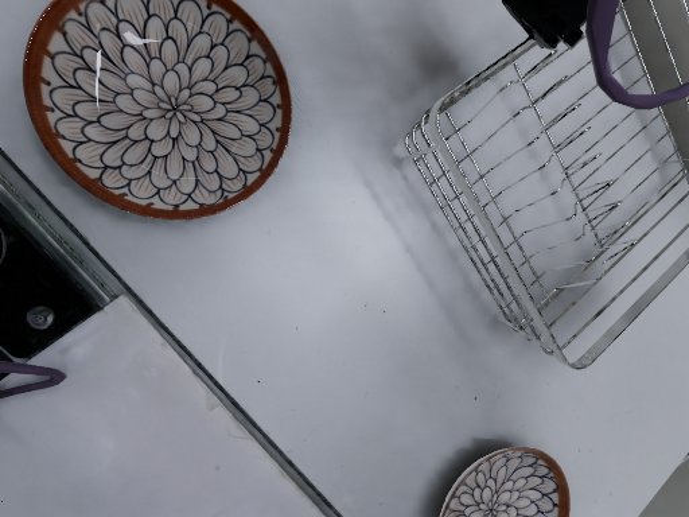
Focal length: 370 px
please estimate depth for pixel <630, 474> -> 585 mm
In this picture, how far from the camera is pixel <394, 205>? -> 424 mm
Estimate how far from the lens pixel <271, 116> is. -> 352 mm
